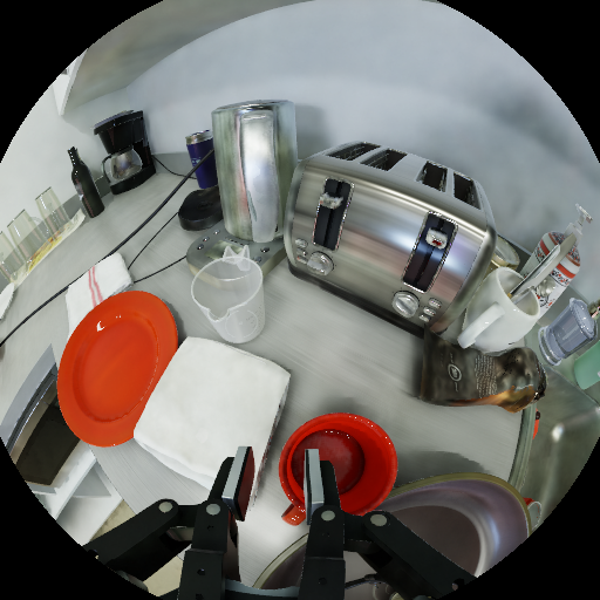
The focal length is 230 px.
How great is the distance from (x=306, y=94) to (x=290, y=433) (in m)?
0.589

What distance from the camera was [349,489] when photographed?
0.570 feet

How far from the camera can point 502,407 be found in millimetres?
209

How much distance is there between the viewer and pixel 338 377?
10.22 inches

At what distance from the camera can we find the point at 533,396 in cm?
17.0

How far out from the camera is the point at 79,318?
0.930 ft

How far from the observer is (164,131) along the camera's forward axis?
2.031 ft

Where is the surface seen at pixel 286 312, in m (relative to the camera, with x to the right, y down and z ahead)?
(-0.019, 0.017, 0.320)

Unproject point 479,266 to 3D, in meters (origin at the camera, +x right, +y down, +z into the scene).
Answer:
(0.184, -0.034, 0.180)

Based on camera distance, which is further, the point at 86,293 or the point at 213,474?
the point at 86,293

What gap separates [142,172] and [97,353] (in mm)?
843

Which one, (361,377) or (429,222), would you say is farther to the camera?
(361,377)

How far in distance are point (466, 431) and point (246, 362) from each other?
0.970ft

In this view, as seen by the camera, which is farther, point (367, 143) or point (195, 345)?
point (367, 143)

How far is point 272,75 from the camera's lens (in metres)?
0.328

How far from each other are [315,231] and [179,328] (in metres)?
0.235

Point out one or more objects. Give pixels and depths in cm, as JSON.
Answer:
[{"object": "white mug", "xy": [503, 331], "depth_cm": 20.1}, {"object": "red plate", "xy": [103, 343], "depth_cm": 27.3}, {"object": "white cloth", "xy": [224, 397], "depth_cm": 21.7}, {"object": "steel electric kettle", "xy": [243, 140], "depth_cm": 20.2}, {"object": "long metal utensil", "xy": [545, 274], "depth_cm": 18.1}, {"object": "coffee maker", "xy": [109, 135], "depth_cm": 49.2}]

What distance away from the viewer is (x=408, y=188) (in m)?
0.196
